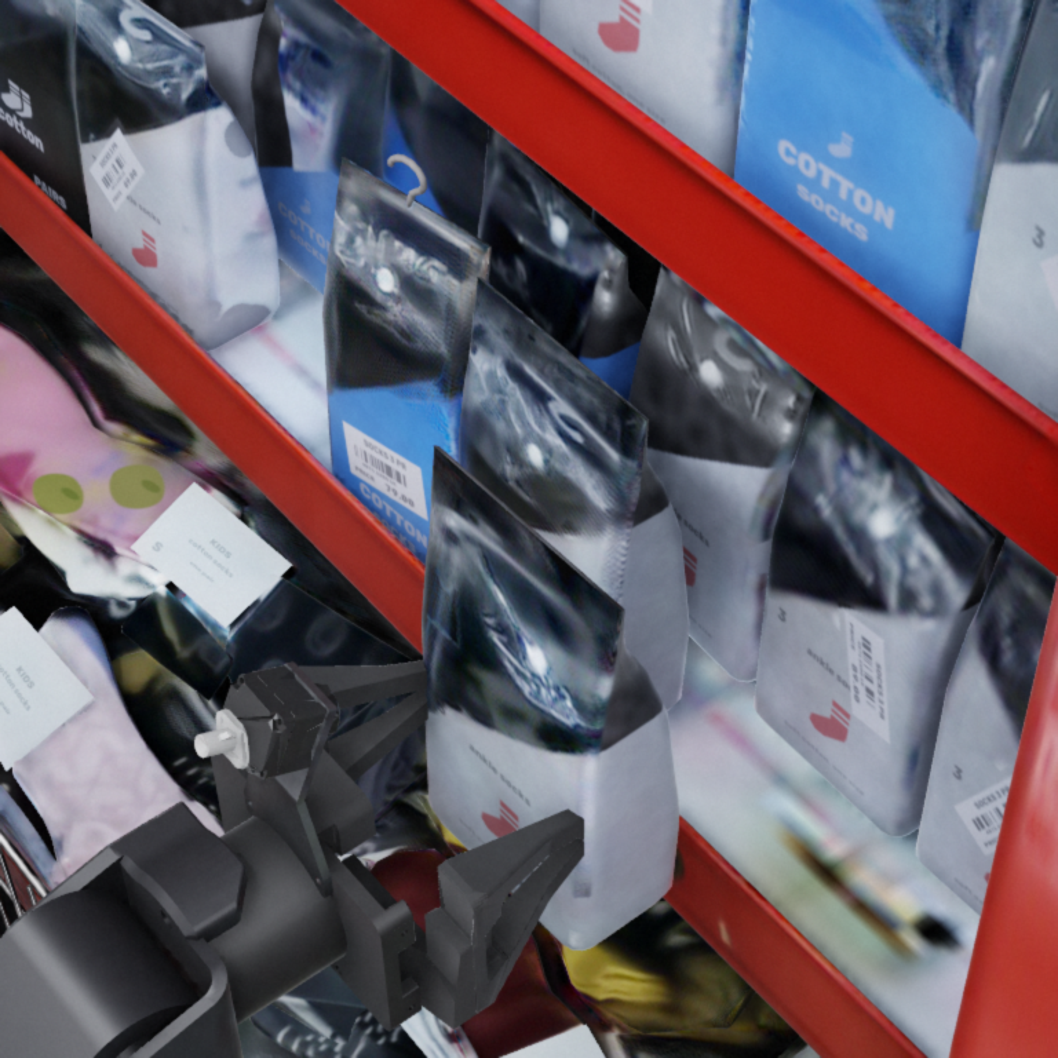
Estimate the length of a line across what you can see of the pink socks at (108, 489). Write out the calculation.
Actual size ≈ 6.8 cm
Edges: (75, 533), (143, 446)
Apparent size = √((143 − 75)² + (533 − 446)²) = 110 px
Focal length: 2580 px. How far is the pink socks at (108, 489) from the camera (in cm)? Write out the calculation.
Depth = focal length × actual size / apparent size = 2580 × 6.8 / 110 = 159.5 cm
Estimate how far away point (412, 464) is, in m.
1.101
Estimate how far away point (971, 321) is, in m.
0.747
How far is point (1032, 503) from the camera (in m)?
0.734
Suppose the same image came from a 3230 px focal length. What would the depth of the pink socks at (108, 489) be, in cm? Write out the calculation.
Depth = focal length × actual size / apparent size = 3230 × 6.8 / 110 = 199.7 cm
